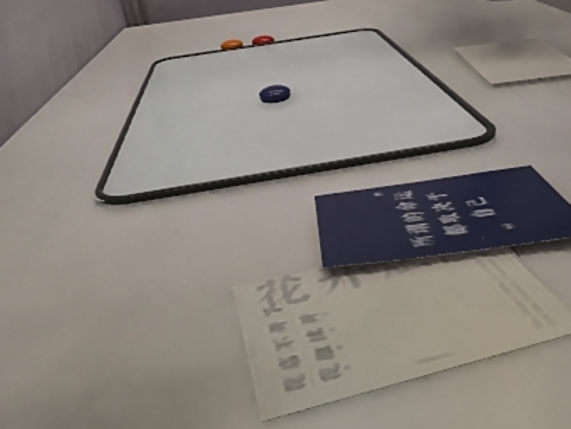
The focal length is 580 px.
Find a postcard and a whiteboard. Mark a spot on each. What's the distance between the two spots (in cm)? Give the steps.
Postcard: pixel (520, 195), depth ~ 34.1 cm
Whiteboard: pixel (191, 117), depth ~ 53.3 cm
Difference in the image plane ~ 25.3 cm
Depth difference = 53.3 - 34.1 = 19.2 cm
Distance = sqrt(difference in the image plane**2 + depth difference**2) = sqrt(25.3**2 + 19.2**2) = 31.8 cm
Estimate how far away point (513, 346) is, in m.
0.24
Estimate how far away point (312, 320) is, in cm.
26.6
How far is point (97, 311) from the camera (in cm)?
29.3
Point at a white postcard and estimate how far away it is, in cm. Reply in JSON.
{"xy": [527, 60], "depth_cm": 57.2}
